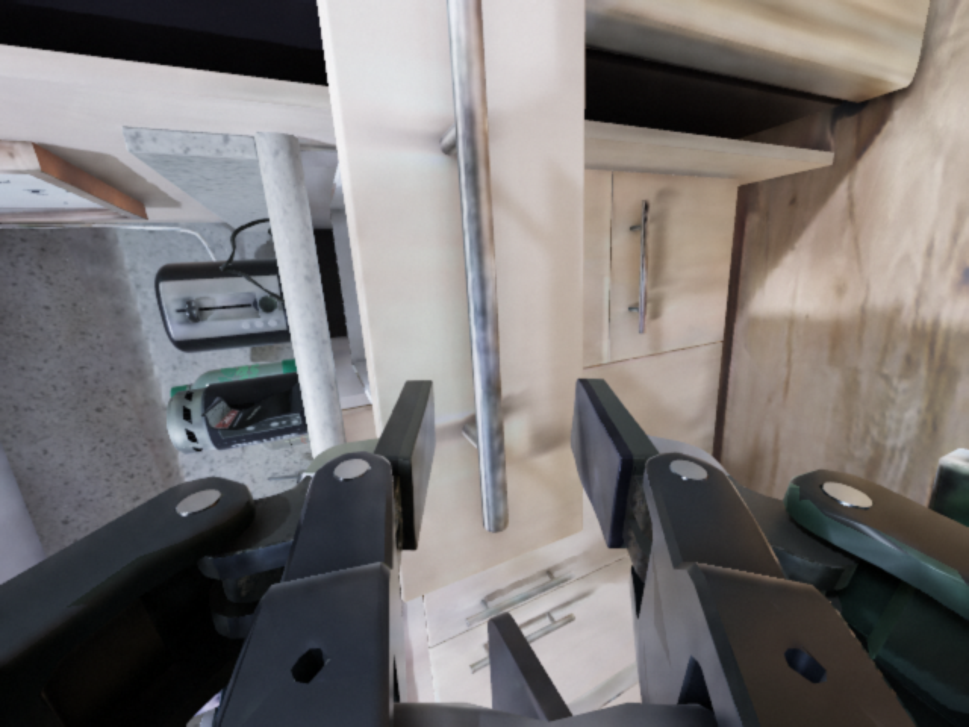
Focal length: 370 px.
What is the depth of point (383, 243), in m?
0.153
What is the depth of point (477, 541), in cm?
20.2
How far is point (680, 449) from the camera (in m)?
0.073
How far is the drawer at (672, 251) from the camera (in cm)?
62.2
